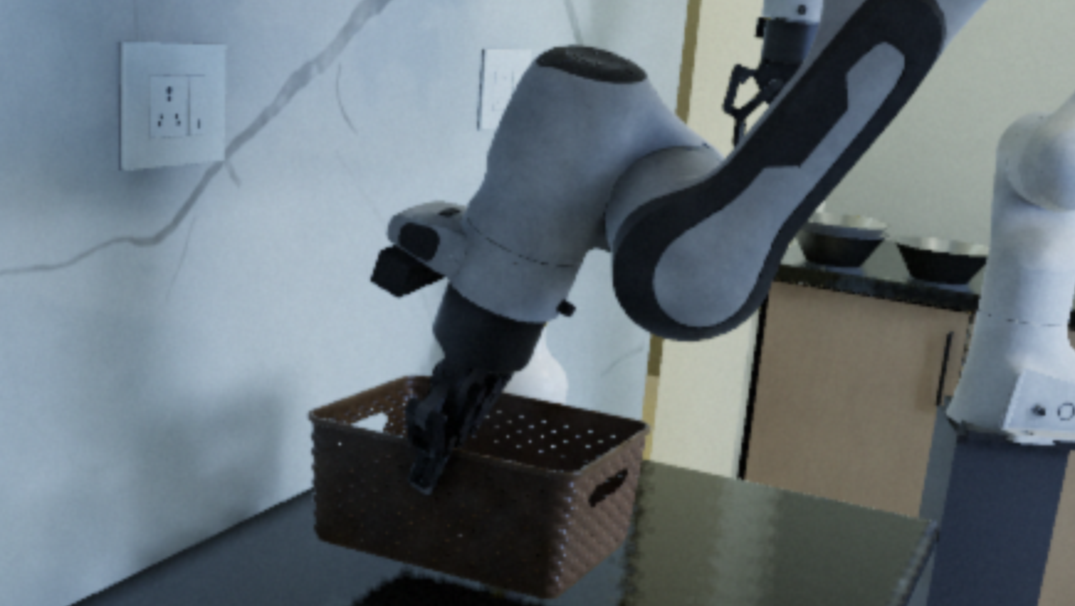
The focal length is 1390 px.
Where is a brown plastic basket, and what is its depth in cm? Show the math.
Position in the image: (525, 545)
Edges: (311, 450), (630, 517)
Span in the image = √((630 - 311)² + (517 - 450)²) = 326 px
Real span ≈ 26.5 cm
Depth = focal length · real span / span in the image = 1390 · 26.5 / 326 = 113.0 cm
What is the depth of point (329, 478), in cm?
109.4
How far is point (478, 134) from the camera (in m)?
1.539
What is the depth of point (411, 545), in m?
1.081
